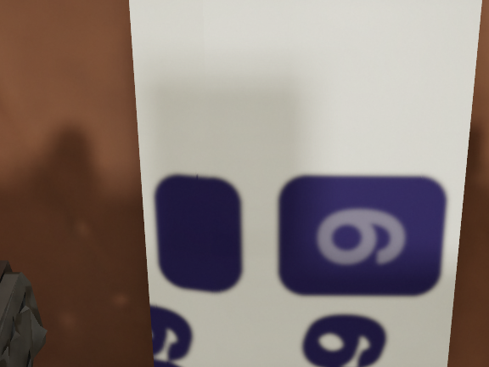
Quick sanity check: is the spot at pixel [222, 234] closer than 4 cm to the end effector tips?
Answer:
yes
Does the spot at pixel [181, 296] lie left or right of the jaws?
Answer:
Hmm, left.
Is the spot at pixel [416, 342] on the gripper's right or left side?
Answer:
Looks like right.
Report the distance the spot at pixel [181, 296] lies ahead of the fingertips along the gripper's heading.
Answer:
2.0 cm forward.
